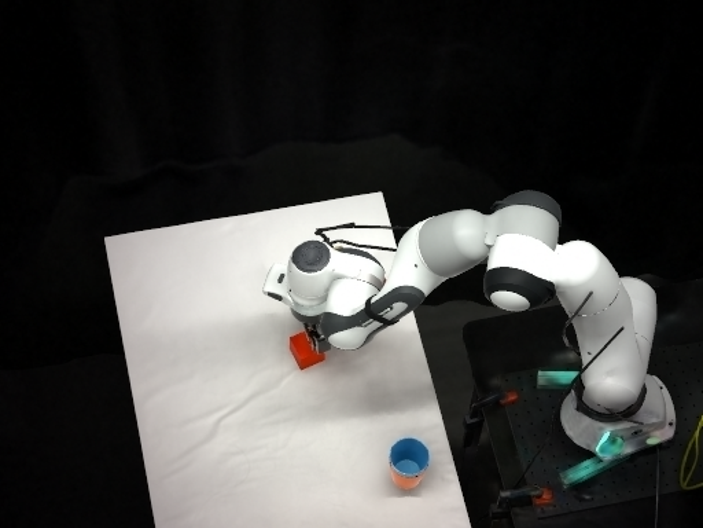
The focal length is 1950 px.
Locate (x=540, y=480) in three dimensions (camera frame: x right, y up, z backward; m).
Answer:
(0.370, -0.423, -3.807)

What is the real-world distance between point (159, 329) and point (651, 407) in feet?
3.29

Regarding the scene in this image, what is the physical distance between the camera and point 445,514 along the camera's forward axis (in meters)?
3.79

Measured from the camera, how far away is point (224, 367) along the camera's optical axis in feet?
12.88

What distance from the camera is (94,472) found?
4854 millimetres

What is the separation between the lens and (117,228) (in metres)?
4.43

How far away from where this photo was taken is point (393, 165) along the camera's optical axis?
4.42 m

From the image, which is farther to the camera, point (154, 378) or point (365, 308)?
point (154, 378)

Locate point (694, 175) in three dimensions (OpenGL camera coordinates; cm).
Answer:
(83.2, 21.5, -472.4)

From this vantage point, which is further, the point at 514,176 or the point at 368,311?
the point at 514,176

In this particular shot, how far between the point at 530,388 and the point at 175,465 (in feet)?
2.38

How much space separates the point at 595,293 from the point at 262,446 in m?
0.84

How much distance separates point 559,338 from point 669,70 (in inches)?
28.61

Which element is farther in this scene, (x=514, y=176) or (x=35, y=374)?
(x=35, y=374)

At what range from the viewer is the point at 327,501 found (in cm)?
379.8

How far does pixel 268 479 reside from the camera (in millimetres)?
3815

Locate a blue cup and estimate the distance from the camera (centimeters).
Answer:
(402, 458), 381.7 centimeters

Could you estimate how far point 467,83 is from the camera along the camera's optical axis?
4.20 m
